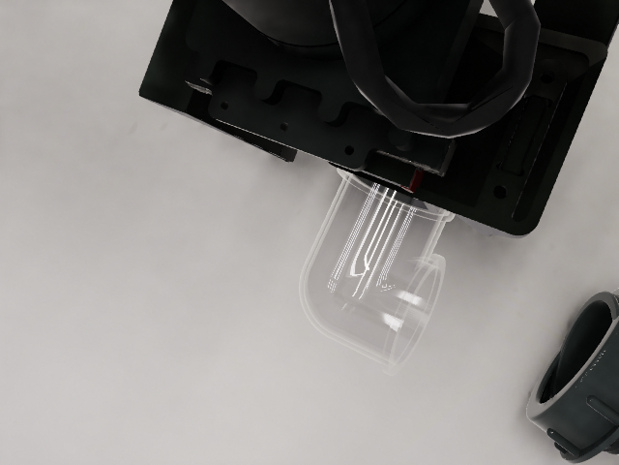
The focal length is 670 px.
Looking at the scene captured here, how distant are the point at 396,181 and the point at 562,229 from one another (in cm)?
14.9

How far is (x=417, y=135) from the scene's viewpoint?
6.40 inches

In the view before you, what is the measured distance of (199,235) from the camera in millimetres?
300

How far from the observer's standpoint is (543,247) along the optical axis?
0.290m

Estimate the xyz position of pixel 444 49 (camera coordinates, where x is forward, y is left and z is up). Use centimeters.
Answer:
(15.8, -3.2, 4.3)

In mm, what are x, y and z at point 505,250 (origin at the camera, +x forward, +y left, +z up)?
(291, -85, -8)

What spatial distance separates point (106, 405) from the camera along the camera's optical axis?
0.949 ft

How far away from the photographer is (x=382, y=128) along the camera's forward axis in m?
0.168

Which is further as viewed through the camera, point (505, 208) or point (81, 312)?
point (81, 312)

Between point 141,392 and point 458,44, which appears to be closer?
point 458,44

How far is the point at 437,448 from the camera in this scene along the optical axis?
278mm

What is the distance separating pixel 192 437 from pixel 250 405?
2.8cm

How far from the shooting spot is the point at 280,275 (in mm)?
295

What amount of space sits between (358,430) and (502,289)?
86mm

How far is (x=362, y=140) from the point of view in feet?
0.556

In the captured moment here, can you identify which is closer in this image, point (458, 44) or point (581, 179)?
point (458, 44)

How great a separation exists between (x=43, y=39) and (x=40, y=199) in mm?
79

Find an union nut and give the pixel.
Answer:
(594, 397)
